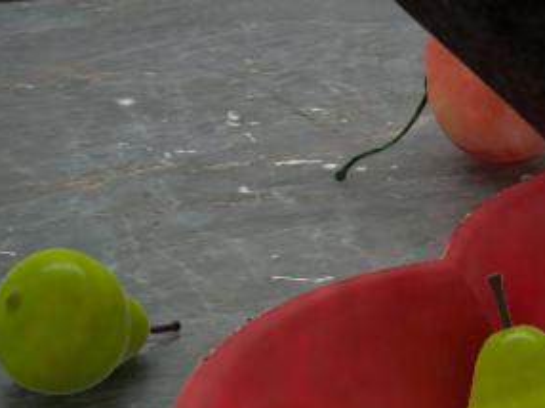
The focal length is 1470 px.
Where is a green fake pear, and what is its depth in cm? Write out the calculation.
Position in the image: (35, 315)
Endpoints: (2, 281), (116, 365)
Apparent size = √((116 − 2)² + (365 − 281)²) = 142 px
Physical size ≈ 3.0 cm
Distance from the camera = focal length × physical size ÷ apparent size = 1470 × 3.0 ÷ 142 = 31.1 cm
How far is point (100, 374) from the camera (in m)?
0.313
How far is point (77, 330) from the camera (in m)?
0.304
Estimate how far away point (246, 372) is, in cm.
23.1
